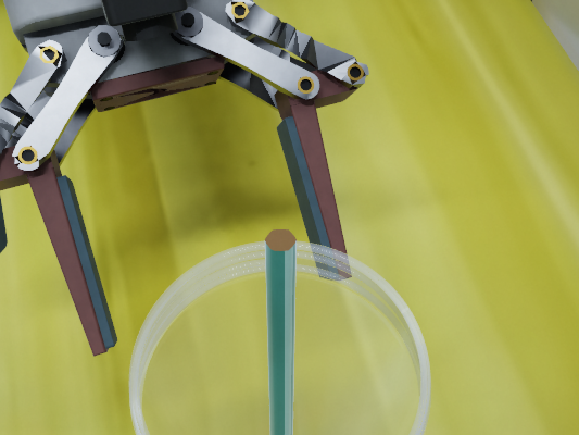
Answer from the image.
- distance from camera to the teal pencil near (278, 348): 201 mm
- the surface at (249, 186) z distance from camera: 417 mm
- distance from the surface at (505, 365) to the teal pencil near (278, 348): 191 mm
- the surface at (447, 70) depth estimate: 467 mm
